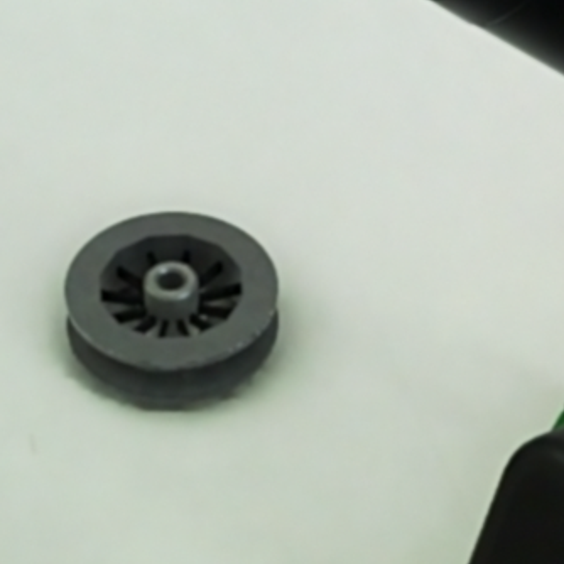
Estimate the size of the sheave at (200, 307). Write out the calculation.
True size ≈ 6.6 cm
Edges: (66, 307), (276, 307)
Apparent size = 276 − 66 = 210 px
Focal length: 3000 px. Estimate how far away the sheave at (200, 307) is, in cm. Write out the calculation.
Depth = focal length × true size / apparent size = 3000 × 6.6 / 210 = 94.3 cm
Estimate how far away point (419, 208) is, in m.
1.00
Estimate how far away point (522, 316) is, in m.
0.96
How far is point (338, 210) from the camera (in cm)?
100.2
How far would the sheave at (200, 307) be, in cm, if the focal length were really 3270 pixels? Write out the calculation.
Depth = focal length × true size / apparent size = 3270 × 6.6 / 210 = 102.8 cm
